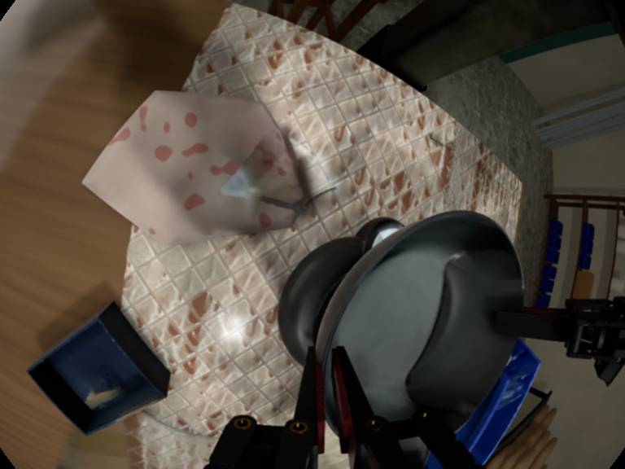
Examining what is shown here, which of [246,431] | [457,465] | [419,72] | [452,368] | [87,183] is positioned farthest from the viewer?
[419,72]

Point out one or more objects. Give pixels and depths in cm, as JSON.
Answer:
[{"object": "navy tray", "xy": [120, 371], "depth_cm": 18.3}]

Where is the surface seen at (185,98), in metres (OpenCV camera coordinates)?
(-0.109, -0.117, 0.186)

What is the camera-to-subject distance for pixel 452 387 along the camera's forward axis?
201 mm

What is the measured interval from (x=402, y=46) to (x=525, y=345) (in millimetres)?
620

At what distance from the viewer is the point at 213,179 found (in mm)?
200

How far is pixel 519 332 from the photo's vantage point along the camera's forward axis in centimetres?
17.4

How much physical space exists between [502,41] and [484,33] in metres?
0.039

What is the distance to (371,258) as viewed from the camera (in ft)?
0.443

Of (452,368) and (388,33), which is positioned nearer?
(452,368)

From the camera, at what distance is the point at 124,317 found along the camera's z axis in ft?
0.604

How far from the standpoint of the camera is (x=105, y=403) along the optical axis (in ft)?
0.572

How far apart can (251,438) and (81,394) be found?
10.67 inches

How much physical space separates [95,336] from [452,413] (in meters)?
0.344

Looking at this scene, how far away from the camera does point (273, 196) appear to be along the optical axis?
222 millimetres

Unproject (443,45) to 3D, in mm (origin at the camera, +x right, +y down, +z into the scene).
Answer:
(264, -383, 383)

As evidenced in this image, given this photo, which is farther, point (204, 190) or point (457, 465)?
point (204, 190)

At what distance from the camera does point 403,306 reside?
204 mm
